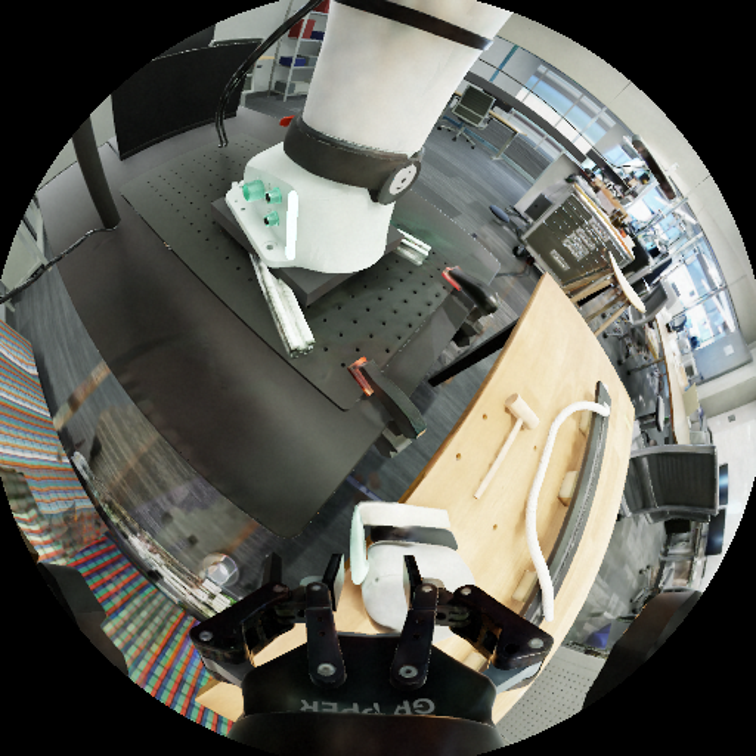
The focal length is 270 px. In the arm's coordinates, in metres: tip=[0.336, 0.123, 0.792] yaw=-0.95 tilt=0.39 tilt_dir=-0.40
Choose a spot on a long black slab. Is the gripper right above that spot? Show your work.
Long black slab: at (585, 486)
Spot straight below the gripper: (300, 483)
Gap right in the picture ≈ 0.429 m
Gap up in the picture ≈ 0.000 m
Picture right, in the arm's axes = (cos(yaw), sin(yaw)) = (cos(-0.95), sin(-0.95)) = (0.582, -0.813)
Picture up, in the arm's axes = (-sin(yaw), cos(yaw)) = (0.813, 0.582)
Move = gap right * picture right + gap up * picture up = 0.429 * (0.582, -0.813) + 0.000 * (0.813, 0.582) = (0.250, -0.349) m
Goal = tip + move = (0.336, 0.123) + (0.250, -0.349) = (0.586, -0.226) m
Length of the move = sqrt(0.250^2 + (-0.349)^2) = 0.429 m
Lined up (within 0.02 m)? 0.429 >= 0.02, so no
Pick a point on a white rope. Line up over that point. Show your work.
White rope: at (538, 480)
Spot straight below the gripper: (300, 483)
Gap right in the picture ≈ 0.333 m
Gap up in the picture ≈ 0.027 m
Picture right, in the arm's axes = (cos(yaw), sin(yaw)) = (cos(-0.95), sin(-0.95)) = (0.582, -0.813)
Picture up, in the arm's axes = (-sin(yaw), cos(yaw)) = (0.813, 0.582)
Move = gap right * picture right + gap up * picture up = 0.333 * (0.582, -0.813) + 0.027 * (0.813, 0.582) = (0.216, -0.255) m
Goal = tip + move = (0.336, 0.123) + (0.216, -0.255) = (0.552, -0.132) m
Length of the move = sqrt(0.216^2 + (-0.255)^2) = 0.334 m
Lined up before moving (within 0.02 m)? 0.334 >= 0.02, so no
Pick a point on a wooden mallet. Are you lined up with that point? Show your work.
Wooden mallet: at (524, 415)
Spot straight below the gripper: (300, 483)
Gap right in the picture ≈ 0.293 m
Gap up in the picture ≈ 0.137 m
Picture right, in the arm's axes = (cos(yaw), sin(yaw)) = (cos(-0.95), sin(-0.95)) = (0.582, -0.813)
Picture up, in the arm's axes = (-sin(yaw), cos(yaw)) = (0.813, 0.582)
Move = gap right * picture right + gap up * picture up = 0.293 * (0.582, -0.813) + 0.137 * (0.813, 0.582) = (0.282, -0.158) m
Goal = tip + move = (0.336, 0.123) + (0.282, -0.158) = (0.618, -0.035) m
Length of the move = sqrt(0.282^2 + (-0.158)^2) = 0.323 m
Lined up (within 0.02 m)? 0.323 >= 0.02, so no
